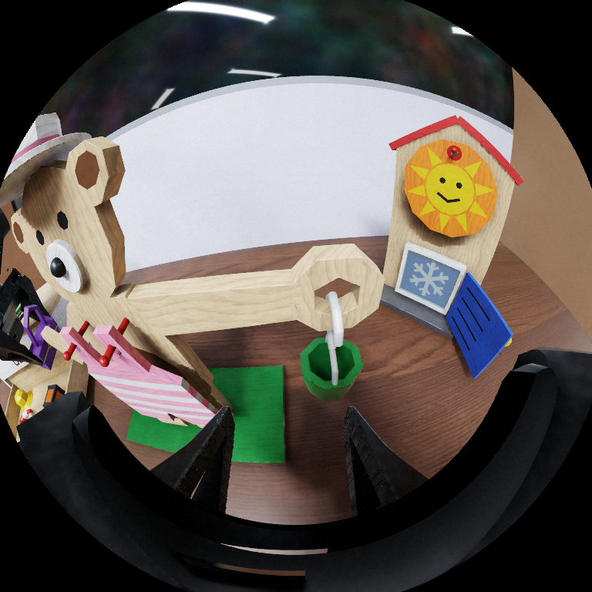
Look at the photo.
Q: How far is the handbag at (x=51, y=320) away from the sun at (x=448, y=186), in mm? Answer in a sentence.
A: Between the handbag at (x=51, y=320) and the sun at (x=448, y=186), the distance is 511 millimetres.
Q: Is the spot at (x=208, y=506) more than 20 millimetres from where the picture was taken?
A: Yes.
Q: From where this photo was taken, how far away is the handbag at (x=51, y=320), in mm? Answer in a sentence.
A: The scene depth at the handbag at (x=51, y=320) is 150 millimetres.
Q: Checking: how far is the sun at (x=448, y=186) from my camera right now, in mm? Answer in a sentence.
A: The camera is separated from the sun at (x=448, y=186) by 176 millimetres.
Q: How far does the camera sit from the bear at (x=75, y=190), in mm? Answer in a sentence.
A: Looking through the camera, the bear at (x=75, y=190) is about 51 millimetres away.
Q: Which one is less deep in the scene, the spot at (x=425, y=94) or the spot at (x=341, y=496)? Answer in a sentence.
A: In the depth comparison of the spot at (x=425, y=94) and the spot at (x=341, y=496), the closer one is the spot at (x=341, y=496).
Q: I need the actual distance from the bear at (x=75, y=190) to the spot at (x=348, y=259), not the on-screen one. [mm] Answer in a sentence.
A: A string stretched from the bear at (x=75, y=190) to the spot at (x=348, y=259) would measure 125 millimetres.
